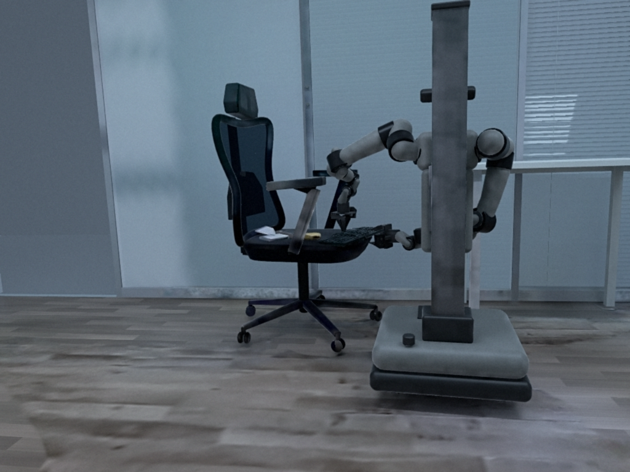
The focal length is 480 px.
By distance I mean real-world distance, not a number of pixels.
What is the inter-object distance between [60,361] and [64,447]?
2.344 ft

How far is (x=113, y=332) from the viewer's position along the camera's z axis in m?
2.345

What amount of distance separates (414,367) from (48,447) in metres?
1.110

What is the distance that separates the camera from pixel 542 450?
1.299 meters

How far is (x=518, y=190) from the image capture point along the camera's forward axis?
250.3 centimetres

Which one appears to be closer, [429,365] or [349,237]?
[429,365]

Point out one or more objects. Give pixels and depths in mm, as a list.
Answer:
- office chair [245,172]: 2260 mm
- black keyboard [346,238]: 2011 mm

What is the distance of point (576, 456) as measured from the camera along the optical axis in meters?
1.267

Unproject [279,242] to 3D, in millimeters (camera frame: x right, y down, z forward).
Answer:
(-156, 28, 2077)

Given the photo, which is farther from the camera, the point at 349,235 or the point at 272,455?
the point at 349,235

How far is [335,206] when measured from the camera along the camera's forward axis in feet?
7.919

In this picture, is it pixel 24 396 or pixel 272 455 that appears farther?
pixel 24 396

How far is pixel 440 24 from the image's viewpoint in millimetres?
1400

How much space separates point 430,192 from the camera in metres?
1.596

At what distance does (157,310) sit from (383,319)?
144.5 centimetres

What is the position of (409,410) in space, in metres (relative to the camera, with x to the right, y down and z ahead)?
(0.301, 0.557, 1.525)

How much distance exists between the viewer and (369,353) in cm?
199.1

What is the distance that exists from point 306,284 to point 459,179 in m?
1.012
